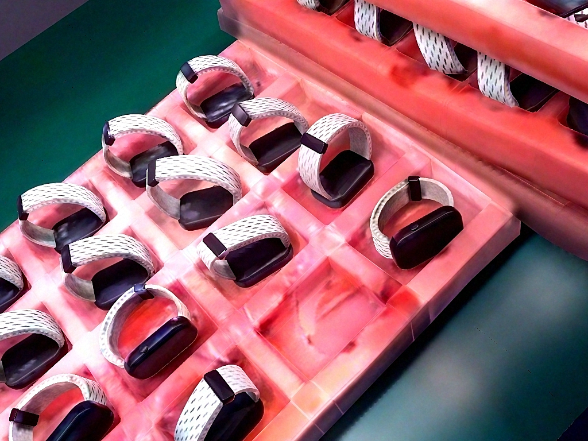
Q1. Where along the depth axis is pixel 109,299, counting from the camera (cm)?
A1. Roughly 45.2 centimeters.

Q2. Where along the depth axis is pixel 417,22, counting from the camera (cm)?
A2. Roughly 36.0 centimeters.

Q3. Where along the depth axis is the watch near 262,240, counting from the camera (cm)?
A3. Roughly 45.0 centimeters.

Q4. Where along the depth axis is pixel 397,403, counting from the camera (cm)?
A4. Roughly 38.1 centimeters.

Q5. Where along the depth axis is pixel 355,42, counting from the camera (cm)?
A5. Roughly 42.8 centimeters.

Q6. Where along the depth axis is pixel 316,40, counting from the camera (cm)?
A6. Roughly 45.2 centimeters.

